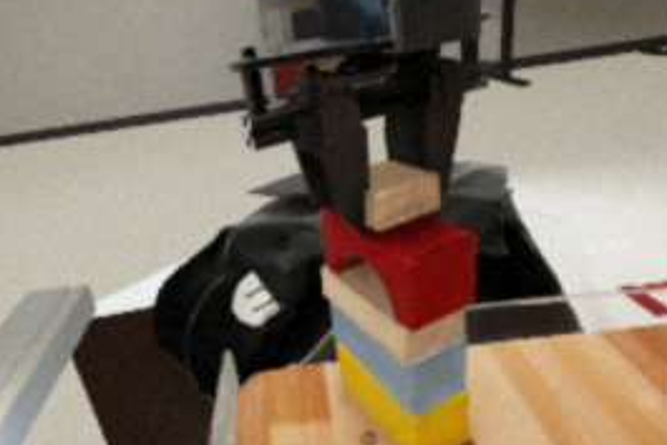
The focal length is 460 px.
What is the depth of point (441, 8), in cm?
12.4
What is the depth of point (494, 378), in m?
0.233
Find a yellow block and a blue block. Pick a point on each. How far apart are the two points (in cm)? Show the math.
Yellow block: at (446, 426), depth ≈ 19.1 cm
Blue block: at (426, 383), depth ≈ 17.9 cm
Offset in the image plane ≈ 2.6 cm
Depth offset = 19.1 - 17.9 = 1.2 cm
Distance = √(offset in the image plane² + depth offset²) = √(2.6² + 1.2²) = 2.9 cm
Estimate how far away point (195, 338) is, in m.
0.384
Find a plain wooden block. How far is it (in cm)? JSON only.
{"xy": [401, 189], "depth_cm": 16.3}
